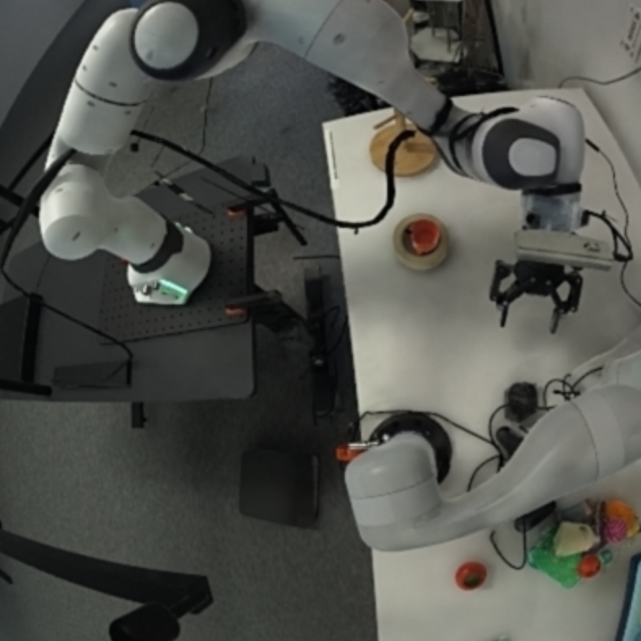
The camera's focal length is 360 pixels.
Measured from the camera, the roll tape at pixel (x=428, y=261) is 66.9cm away.
From the lens, the blue toy sink at pixel (x=638, y=558) is about 40.3cm away.
From where the picture was taken, the surface at (x=236, y=601) is about 136.0cm away.
Comparing the surface at (x=610, y=534) and the surface at (x=344, y=85), the smaller distance from the camera belongs to the surface at (x=610, y=534).
